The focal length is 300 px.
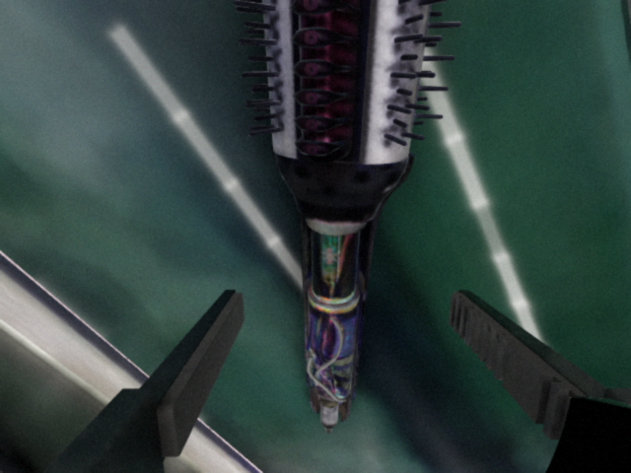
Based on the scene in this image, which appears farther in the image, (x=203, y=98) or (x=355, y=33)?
(x=203, y=98)

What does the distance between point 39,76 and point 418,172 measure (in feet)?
0.761

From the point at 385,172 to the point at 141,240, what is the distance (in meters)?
0.179

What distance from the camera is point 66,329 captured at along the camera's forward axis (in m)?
0.247

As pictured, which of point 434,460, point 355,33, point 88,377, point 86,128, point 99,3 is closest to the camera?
point 355,33

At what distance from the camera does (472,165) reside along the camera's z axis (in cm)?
19.2

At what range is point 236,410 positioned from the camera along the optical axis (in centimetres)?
29.2

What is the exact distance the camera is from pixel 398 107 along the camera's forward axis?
0.112 m

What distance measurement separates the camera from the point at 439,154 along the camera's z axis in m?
0.189

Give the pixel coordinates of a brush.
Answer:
(328, 56)

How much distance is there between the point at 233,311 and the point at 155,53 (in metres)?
0.158

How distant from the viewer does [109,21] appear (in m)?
0.160

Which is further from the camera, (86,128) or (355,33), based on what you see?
(86,128)

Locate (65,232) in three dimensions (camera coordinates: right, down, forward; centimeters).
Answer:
(-17.8, -0.3, 21.2)

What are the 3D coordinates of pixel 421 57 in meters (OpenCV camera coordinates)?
(0.042, -0.071, 0.118)

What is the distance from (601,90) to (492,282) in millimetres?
136

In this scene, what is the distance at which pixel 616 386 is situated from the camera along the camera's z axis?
27.7 cm

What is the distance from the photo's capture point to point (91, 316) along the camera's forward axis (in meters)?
0.244
